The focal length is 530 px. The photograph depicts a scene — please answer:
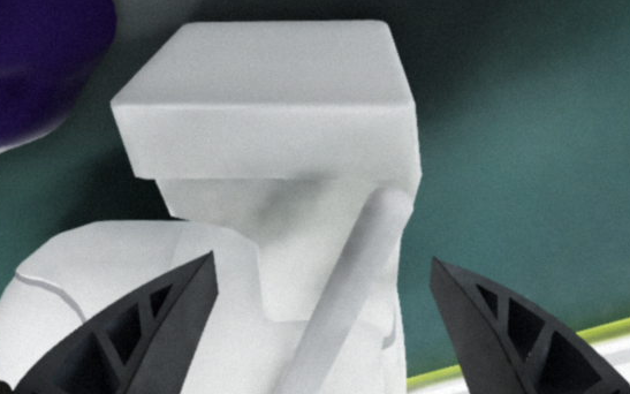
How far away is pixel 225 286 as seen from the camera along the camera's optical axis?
0.16m

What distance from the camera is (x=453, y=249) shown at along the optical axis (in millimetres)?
263

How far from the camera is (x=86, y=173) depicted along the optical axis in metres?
0.22

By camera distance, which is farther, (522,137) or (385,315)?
(522,137)

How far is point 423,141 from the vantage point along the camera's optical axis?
21.7 centimetres

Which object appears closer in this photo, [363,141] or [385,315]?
[363,141]

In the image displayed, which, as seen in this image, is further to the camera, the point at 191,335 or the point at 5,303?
the point at 5,303

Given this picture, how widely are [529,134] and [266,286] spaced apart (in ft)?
0.43

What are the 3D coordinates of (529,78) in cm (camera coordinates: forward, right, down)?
(19.9, 8.1, -4.4)

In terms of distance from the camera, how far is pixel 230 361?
0.16 m

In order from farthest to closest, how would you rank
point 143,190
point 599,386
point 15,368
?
point 143,190 → point 15,368 → point 599,386

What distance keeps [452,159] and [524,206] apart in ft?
0.16

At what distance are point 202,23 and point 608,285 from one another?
0.25 meters

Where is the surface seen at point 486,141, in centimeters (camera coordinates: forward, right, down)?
(21.8, 7.1, -2.3)

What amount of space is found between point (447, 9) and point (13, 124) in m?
0.15

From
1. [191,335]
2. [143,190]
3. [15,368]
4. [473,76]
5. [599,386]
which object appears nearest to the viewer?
[599,386]

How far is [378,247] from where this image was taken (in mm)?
109

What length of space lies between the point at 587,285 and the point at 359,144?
8.87 inches

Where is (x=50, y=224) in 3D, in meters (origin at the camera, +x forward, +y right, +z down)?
(0.244, -0.119, 0.012)

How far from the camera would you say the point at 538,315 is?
12.0 cm

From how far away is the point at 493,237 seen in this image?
0.26 m

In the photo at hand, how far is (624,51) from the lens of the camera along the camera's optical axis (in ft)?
0.63

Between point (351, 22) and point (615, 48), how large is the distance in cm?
9.8
